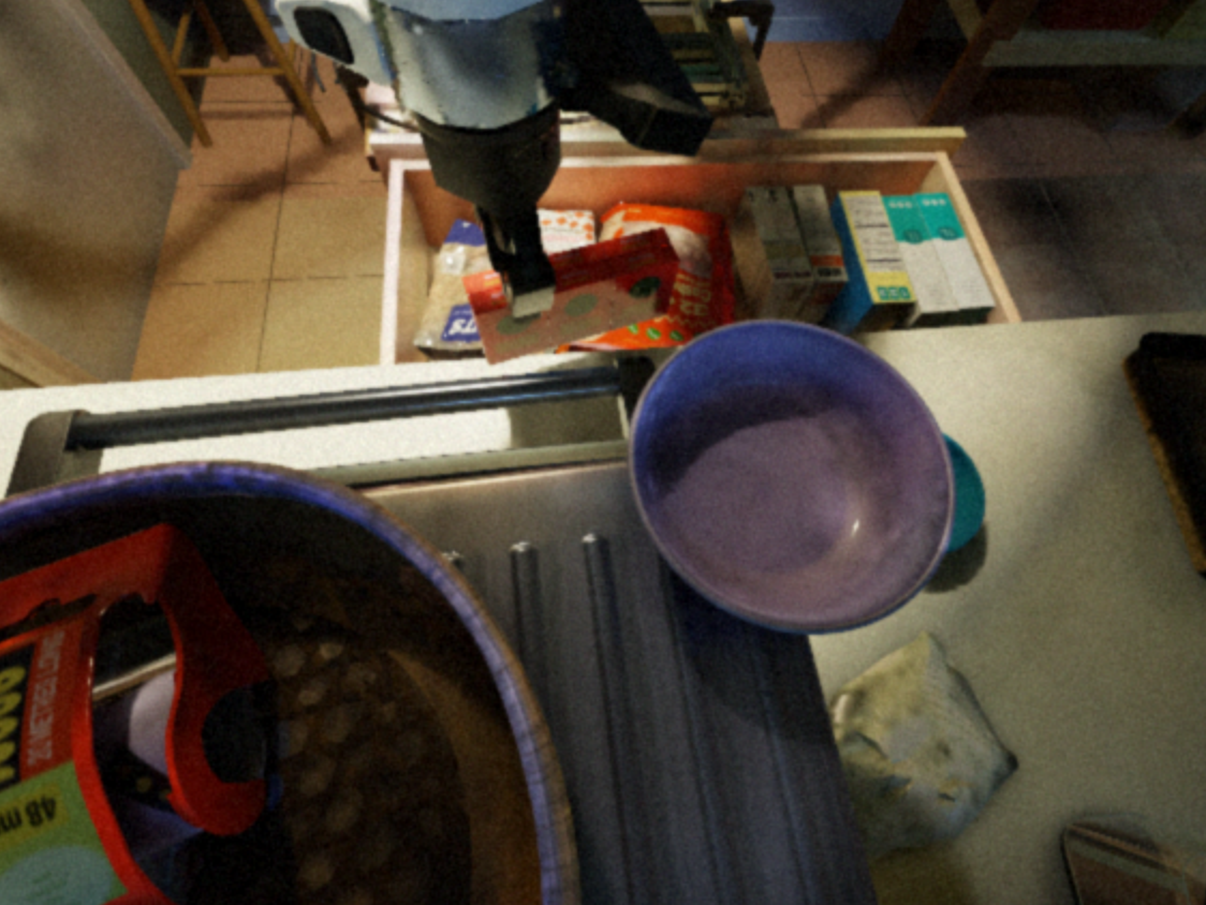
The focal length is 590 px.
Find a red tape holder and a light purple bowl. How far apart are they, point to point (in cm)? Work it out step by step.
Red tape holder: pixel (37, 852), depth: about 13.2 cm
Light purple bowl: pixel (837, 475), depth: about 24.6 cm
Offset across the image: about 23.3 cm
Depth offset = 24.6 - 13.2 = 11.4 cm
Straight-line distance = sqrt(offset across the image^2 + depth offset^2) = sqrt(23.3^2 + 11.4^2) = 25.9 cm
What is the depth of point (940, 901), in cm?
40.8
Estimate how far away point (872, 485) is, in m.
0.24
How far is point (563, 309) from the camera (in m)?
0.45
